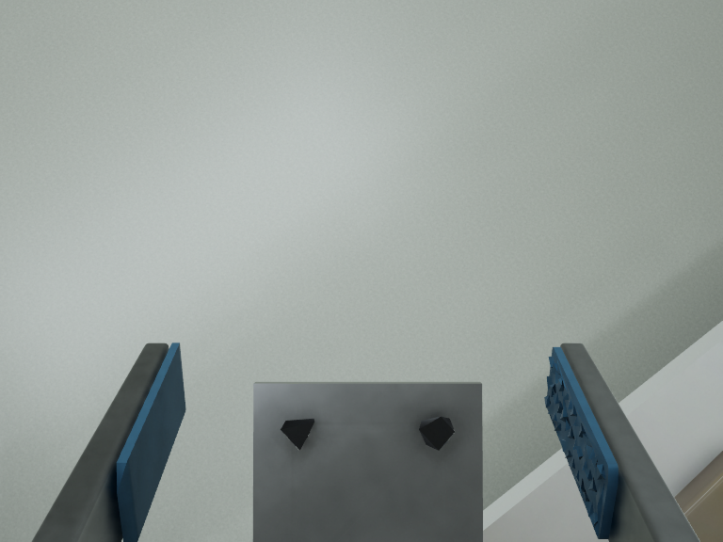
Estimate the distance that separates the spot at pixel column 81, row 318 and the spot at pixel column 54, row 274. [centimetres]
8 cm

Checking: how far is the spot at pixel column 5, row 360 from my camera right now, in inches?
47 in

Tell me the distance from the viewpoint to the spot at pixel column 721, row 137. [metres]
1.40 m

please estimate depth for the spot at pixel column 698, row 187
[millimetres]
1373 mm

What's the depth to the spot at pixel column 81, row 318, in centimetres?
123 cm

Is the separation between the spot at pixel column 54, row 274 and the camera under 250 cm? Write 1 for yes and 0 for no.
1

